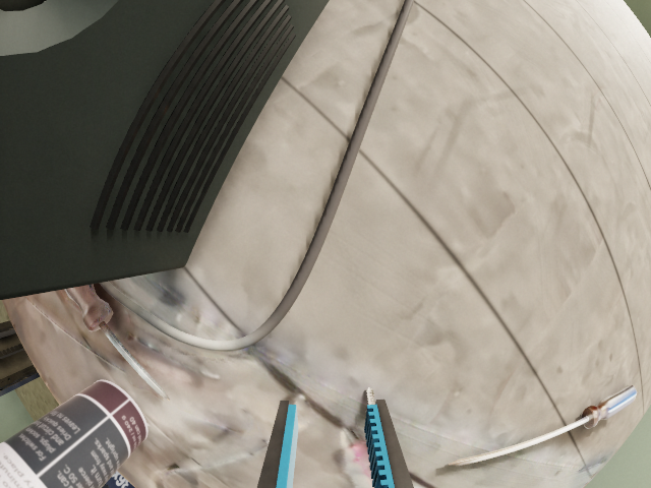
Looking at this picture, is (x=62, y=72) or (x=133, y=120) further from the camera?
(x=133, y=120)

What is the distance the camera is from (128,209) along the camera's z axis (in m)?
0.070

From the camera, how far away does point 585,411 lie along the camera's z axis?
0.436ft

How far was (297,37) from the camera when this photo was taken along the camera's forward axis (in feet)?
0.366

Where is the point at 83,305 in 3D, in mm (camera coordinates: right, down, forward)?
(-142, 36, 119)

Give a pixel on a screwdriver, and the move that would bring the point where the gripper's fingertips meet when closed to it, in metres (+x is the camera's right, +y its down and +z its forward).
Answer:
(100, 319), offset (-0.132, -0.027, 0.021)

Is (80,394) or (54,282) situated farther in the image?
(80,394)

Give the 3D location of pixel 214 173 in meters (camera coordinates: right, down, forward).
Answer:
(-0.047, -0.030, 0.109)

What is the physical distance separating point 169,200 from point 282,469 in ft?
0.321

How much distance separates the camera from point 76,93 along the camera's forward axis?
35 mm

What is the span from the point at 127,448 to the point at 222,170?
0.180m

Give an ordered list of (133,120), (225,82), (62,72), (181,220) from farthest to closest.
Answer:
(181,220) > (225,82) > (133,120) > (62,72)

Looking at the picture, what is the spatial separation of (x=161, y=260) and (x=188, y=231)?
18 mm

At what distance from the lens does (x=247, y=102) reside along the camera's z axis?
4.15 inches

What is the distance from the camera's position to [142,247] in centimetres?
8.6

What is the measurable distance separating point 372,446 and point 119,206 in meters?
0.113

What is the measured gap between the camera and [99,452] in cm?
8.8

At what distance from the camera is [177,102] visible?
0.068 meters
